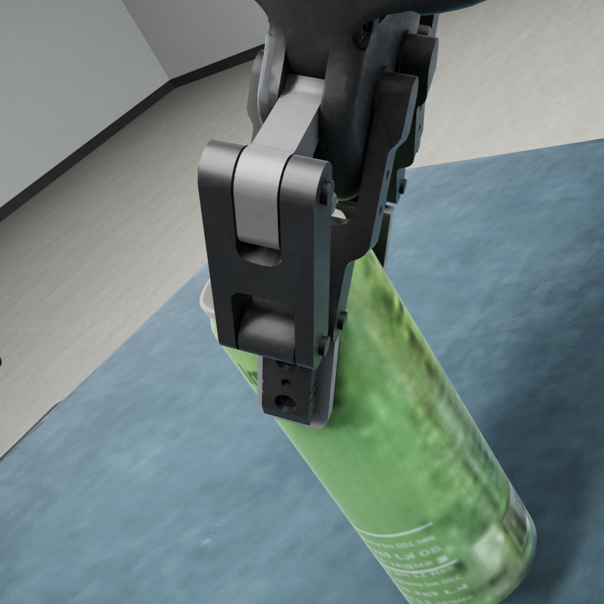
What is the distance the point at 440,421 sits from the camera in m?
0.260

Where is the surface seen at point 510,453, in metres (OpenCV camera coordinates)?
(0.099, 0.072, 0.385)

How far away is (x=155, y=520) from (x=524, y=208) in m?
0.326

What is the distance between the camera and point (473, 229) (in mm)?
585

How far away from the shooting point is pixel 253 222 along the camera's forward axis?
6.39 inches

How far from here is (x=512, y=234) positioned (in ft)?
1.807

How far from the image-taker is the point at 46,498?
1.886 feet

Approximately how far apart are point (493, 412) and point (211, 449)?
7.53 inches

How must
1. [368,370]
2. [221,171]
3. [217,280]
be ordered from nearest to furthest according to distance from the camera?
1. [221,171]
2. [217,280]
3. [368,370]

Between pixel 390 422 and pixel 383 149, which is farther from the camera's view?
pixel 390 422

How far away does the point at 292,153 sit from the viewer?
0.522 feet

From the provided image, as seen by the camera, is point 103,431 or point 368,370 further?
point 103,431

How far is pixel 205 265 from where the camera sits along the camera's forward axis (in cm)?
79.8

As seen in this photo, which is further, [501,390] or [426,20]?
[501,390]

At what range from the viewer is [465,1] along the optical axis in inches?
6.58

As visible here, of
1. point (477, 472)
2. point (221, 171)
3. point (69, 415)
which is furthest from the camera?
point (69, 415)

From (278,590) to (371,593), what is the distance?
0.052m

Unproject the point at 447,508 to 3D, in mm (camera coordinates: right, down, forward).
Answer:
(47, 68, 265)

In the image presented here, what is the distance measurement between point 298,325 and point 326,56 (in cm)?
5.8

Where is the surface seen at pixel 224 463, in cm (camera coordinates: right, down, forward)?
(-4.8, 9.9, 49.9)

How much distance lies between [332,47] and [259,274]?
0.049 meters

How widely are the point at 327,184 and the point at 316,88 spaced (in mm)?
29

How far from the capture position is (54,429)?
66.3cm
